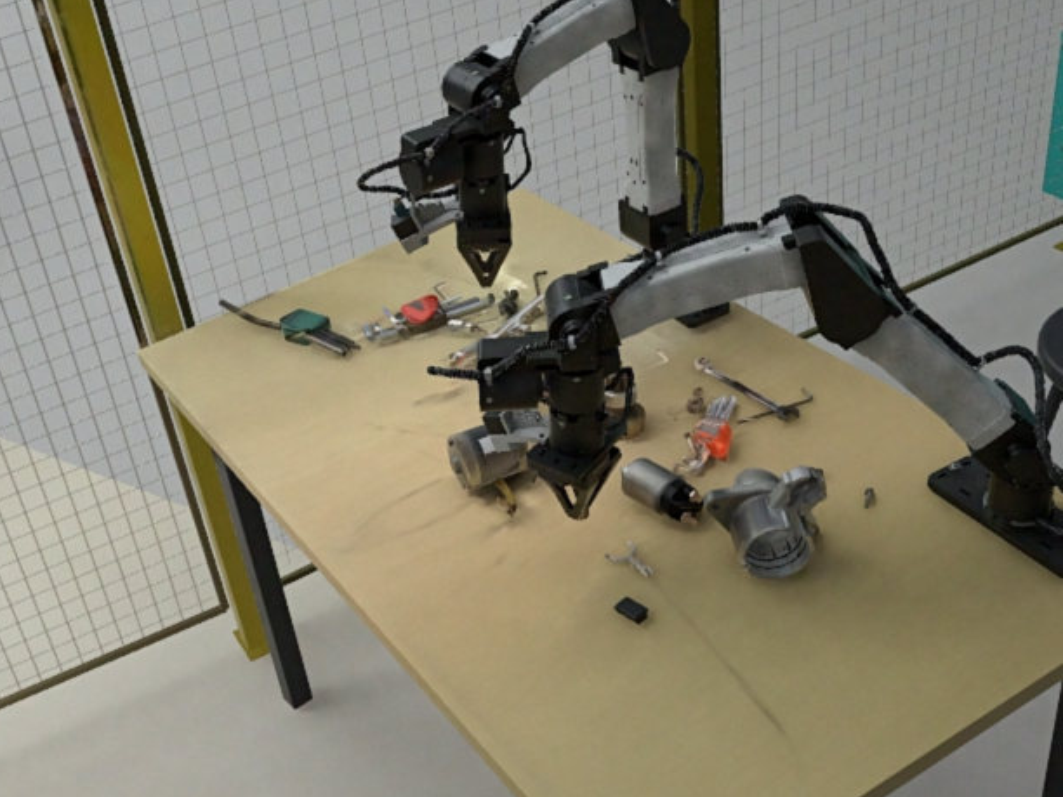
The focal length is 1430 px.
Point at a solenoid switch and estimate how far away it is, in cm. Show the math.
Location: (662, 490)
Endpoints: (620, 468), (700, 512)
Size in pixels = √((700 - 620)² + (512 - 468)²) = 91 px
True size ≈ 10.9 cm
Distance = focal length · true size / size in pixels = 1430 · 10.9 / 91 = 171.3 cm
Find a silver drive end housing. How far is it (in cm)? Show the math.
Location: (777, 523)
Endpoints: (749, 469), (806, 562)
Size in pixels = √((806 - 749)² + (562 - 469)²) = 109 px
True size ≈ 12.0 cm
Distance = focal length · true size / size in pixels = 1430 · 12.0 / 109 = 157.4 cm
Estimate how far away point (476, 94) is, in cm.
163.8
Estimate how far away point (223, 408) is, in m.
1.937
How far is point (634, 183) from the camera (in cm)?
186.8
